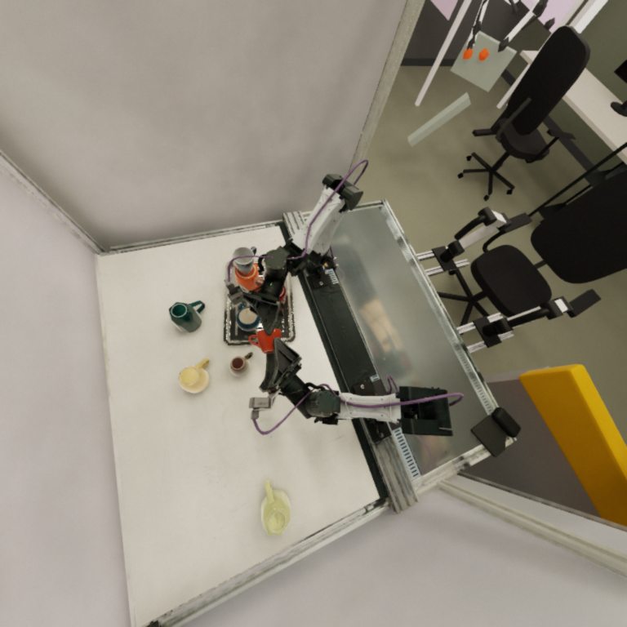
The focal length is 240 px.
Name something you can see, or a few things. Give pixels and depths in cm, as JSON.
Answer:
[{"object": "yellow mug", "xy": [191, 384], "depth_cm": 72.2}, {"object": "light green mug", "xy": [270, 506], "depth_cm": 65.0}, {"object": "small red cup", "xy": [267, 342], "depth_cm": 62.2}, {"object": "black rounded block", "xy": [508, 423], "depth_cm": 91.2}, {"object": "dark green mug", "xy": [188, 314], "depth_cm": 78.6}]

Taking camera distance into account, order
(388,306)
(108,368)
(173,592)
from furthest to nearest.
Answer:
(388,306) > (108,368) > (173,592)

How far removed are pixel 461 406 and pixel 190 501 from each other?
0.975 m

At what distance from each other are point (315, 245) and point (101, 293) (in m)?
0.782

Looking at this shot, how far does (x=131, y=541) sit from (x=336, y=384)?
714mm

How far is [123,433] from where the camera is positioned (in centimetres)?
73.6

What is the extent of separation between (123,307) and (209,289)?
0.954ft

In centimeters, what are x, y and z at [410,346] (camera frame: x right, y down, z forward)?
(39.5, 13.5, 99.7)

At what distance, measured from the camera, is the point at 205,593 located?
663 millimetres

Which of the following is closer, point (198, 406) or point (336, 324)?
point (198, 406)

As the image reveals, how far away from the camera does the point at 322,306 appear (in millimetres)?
997

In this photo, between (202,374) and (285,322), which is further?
(285,322)

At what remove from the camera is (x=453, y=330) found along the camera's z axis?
1074 millimetres

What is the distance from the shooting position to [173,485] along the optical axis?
0.712 metres

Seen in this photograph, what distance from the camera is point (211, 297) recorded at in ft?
3.059

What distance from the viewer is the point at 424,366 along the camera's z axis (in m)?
0.977

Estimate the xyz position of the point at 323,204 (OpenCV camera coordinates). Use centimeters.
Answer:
(2.8, -29.6, 66.3)

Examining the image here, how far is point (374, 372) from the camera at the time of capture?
3.068 ft
